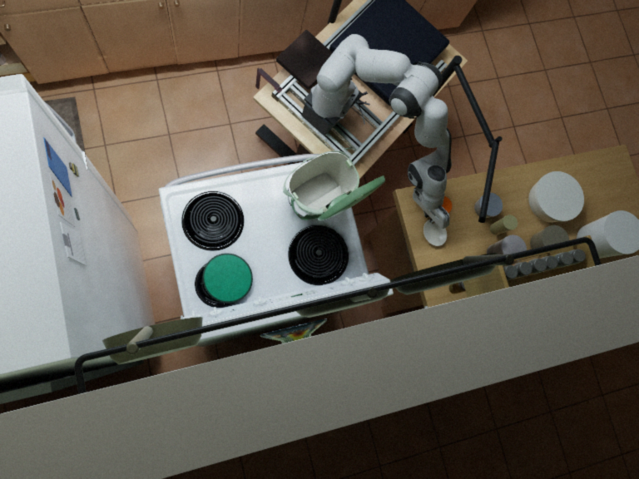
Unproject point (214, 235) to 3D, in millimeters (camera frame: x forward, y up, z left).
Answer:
(2181, 15, 426)

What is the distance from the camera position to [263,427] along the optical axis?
0.84 meters

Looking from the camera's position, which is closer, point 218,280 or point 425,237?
point 218,280

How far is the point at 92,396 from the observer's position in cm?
81.5

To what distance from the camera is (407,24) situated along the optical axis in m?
2.55

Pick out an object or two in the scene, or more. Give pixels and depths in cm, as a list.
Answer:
- oven door handle (182, 180): 224.4 cm
- green round lid (235, 276): 210.9 cm
- heating element (214, 218): 216.0 cm
- decorative wall plate (304, 328): 157.4 cm

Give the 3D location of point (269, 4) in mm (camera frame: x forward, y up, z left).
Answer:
(2778, 1211, 255)

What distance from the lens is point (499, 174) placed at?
2414 mm

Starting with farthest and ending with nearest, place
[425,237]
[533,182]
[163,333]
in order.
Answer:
[533,182] > [425,237] > [163,333]

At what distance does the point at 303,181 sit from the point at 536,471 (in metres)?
2.22

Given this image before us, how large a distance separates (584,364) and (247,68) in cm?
273.1

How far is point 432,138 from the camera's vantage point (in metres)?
1.91

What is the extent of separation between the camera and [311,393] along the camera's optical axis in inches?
34.13

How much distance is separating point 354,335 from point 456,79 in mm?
3011

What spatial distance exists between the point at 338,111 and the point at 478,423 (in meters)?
1.98

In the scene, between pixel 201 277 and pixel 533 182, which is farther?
pixel 533 182

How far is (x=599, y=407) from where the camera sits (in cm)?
323.0

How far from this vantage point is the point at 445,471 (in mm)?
3008
